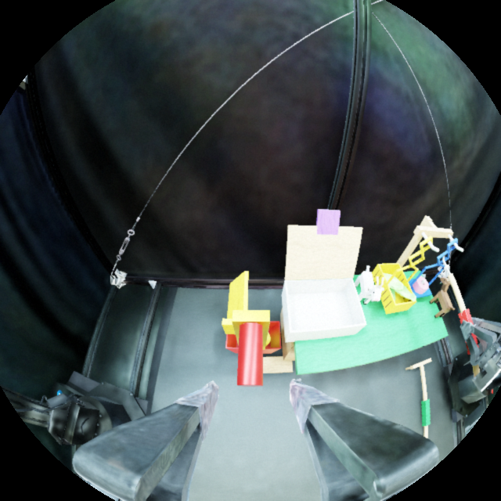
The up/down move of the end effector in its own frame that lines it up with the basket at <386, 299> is 3.6 centimeters down.
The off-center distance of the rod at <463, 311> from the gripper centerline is 34.2 centimeters right.
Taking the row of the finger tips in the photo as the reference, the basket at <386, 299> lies above it.
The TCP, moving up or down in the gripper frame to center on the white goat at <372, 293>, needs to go 1.7 centimeters down.
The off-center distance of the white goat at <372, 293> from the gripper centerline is 19.5 centimeters right.
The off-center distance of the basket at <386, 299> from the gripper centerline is 24.1 centimeters right.
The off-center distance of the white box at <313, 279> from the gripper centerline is 10.2 centimeters right.
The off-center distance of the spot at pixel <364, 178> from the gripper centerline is 21.2 centimeters right.
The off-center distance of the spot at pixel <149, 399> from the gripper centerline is 23.2 centimeters left.
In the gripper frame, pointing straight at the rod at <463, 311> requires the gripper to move down.
